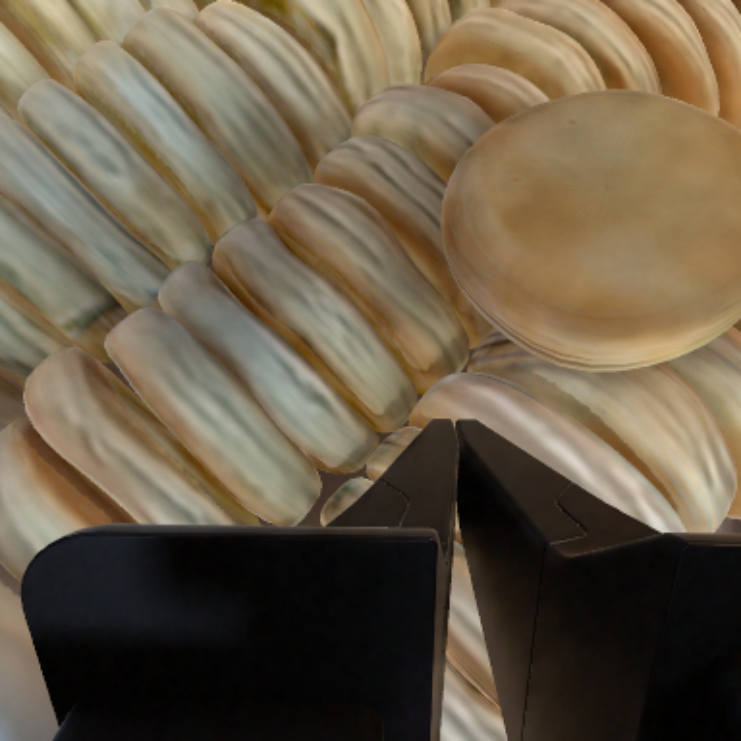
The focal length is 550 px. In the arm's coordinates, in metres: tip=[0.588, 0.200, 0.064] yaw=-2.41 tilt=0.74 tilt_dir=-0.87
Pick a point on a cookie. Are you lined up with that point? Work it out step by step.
Cookie: at (278, 467)
Spot straight below the gripper: (436, 480)
Offset right in the picture: about -0.047 m
Offset up in the picture: about 0.007 m
Picture right, in the arm's axes = (cos(yaw), sin(yaw)) = (cos(-2.41), sin(-2.41)) = (-0.744, -0.668)
Picture up, in the arm's axes = (-sin(yaw), cos(yaw)) = (0.668, -0.744)
Move = offset right * picture right + offset up * picture up = -0.047 * (-0.744, -0.668) + 0.007 * (0.668, -0.744) = (0.040, 0.026) m
New position = tip + move = (0.588, 0.200) + (0.040, 0.026) = (0.628, 0.226) m
Distance to move = sqrt(0.040^2 + 0.026^2) = 0.048 m
Lined up (within 0.02 m)? 0.048 >= 0.02, so no
